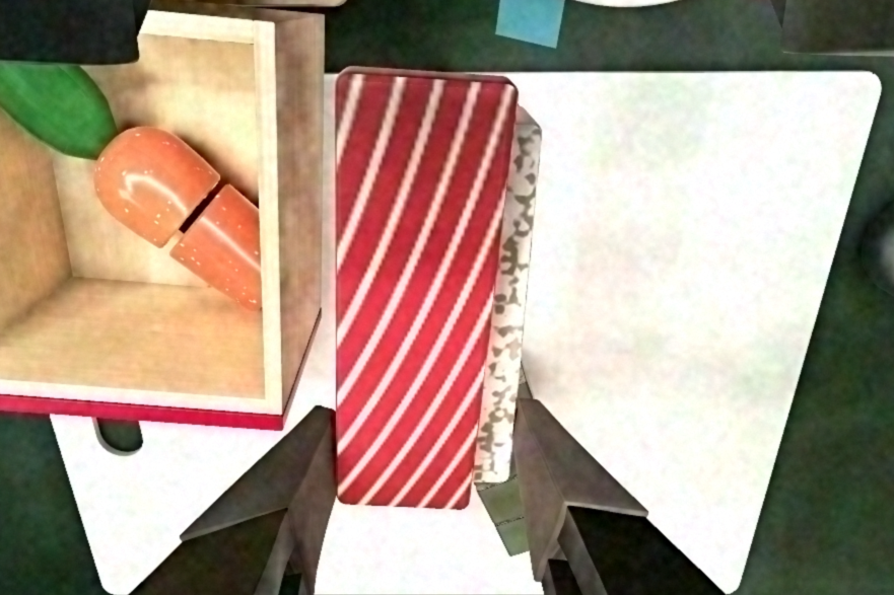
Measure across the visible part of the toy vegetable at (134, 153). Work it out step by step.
Real size ≈ 3.2 cm
Opposite edges: (100, 201), (153, 127)
Size in the image = sqrt((153 - 100)^2 + (201 - 127)^2) = 91 px
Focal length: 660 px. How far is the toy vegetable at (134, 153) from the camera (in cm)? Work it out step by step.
Distance from the camera = focal length * real size / size in the image = 660 * 3.2 / 91 = 23.2 cm
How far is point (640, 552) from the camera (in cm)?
9.3
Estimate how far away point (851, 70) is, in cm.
25.6
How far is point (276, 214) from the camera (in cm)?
18.4
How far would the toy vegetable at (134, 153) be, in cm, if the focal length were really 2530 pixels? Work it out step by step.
Distance from the camera = focal length * real size / size in the image = 2530 * 3.2 / 91 = 89.0 cm
